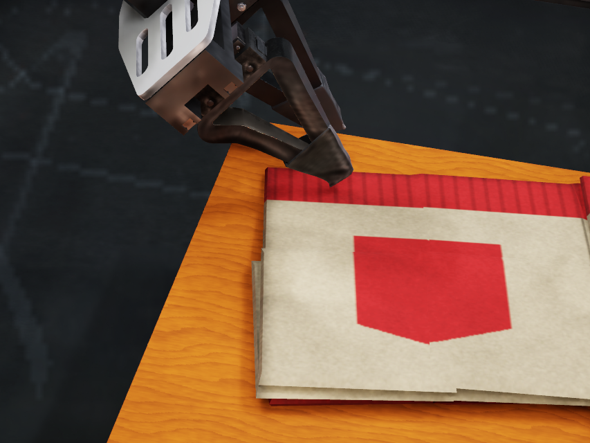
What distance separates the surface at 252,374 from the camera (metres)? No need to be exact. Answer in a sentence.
The photo places the surface at 252,374 at a depth of 0.74m.

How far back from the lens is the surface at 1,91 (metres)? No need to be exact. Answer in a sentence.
The surface at 1,91 is at a depth of 1.08m.

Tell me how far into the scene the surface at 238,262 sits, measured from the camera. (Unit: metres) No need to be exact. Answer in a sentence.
The range from the camera to the surface at 238,262 is 0.80m.

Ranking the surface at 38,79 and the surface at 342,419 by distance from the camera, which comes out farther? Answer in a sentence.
Of the surface at 38,79 and the surface at 342,419, the camera is farther from the surface at 38,79.

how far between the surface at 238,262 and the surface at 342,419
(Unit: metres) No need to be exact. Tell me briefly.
Straight-line distance, the surface at 238,262 to the surface at 342,419: 0.11m.

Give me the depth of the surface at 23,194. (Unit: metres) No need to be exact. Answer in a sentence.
In this image, the depth of the surface at 23,194 is roughly 1.00m.

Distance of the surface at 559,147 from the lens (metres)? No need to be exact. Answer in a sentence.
Seen from the camera, the surface at 559,147 lies at a depth of 1.07m.

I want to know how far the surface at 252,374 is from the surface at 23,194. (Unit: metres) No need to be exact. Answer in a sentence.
Measured in 3D, the distance from the surface at 252,374 to the surface at 23,194 is 0.30m.

